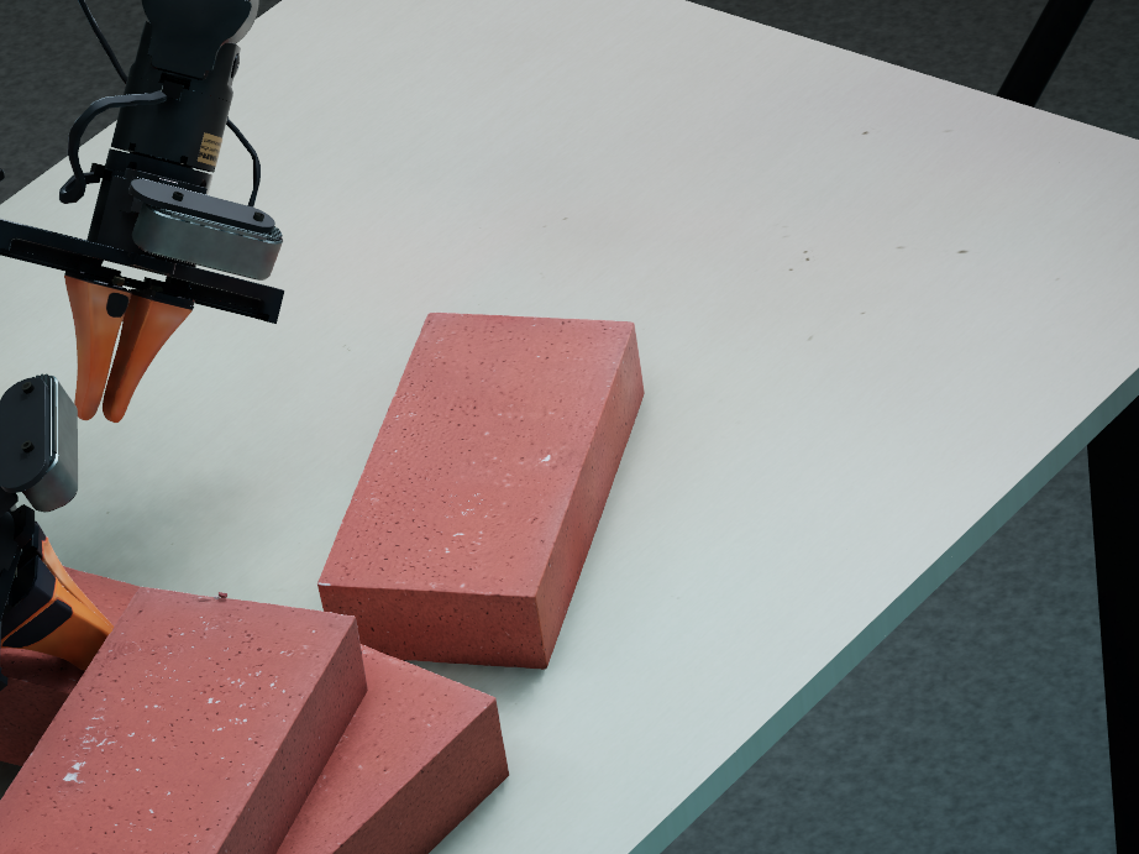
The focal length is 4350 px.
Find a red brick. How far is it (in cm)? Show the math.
Position in the image: (426, 574)
Endpoints: (375, 440), (599, 520)
Apparent size = √((599 − 375)² + (520 − 440)²) = 238 px
Real size ≈ 12.8 cm
Depth = focal length × real size ÷ apparent size = 4350 × 12.8 ÷ 238 = 233.9 cm
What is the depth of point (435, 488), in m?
2.297
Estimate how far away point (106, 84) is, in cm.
421.1
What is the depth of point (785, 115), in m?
2.625
